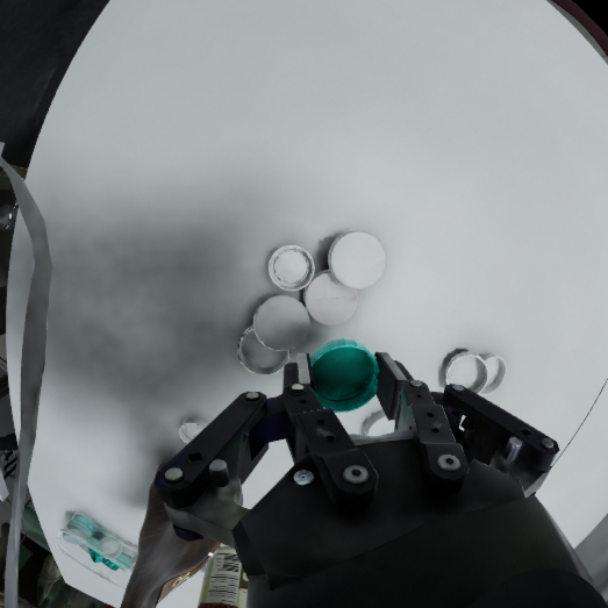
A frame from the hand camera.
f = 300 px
Checking: how far is the white disc at pixel (365, 269) from my camera right now? In mm, please.

approx. 197 millimetres

What's the camera's distance to the spot at pixel (280, 399)? In mm, please.

approx. 120 millimetres

Depth-wise, which is further back, the spot at pixel (179, 551) or the spot at pixel (206, 498)?

the spot at pixel (179, 551)

Does the spot at pixel (306, 424) or the spot at pixel (219, 589) sit farther from the camera?

the spot at pixel (219, 589)

Compute the depth of the spot at pixel (322, 383) in camera coordinates. In mm, please.

approx. 165 millimetres

Can you tell how far the spot at pixel (431, 456) is from the camera? In mm, please.

approx. 68 millimetres

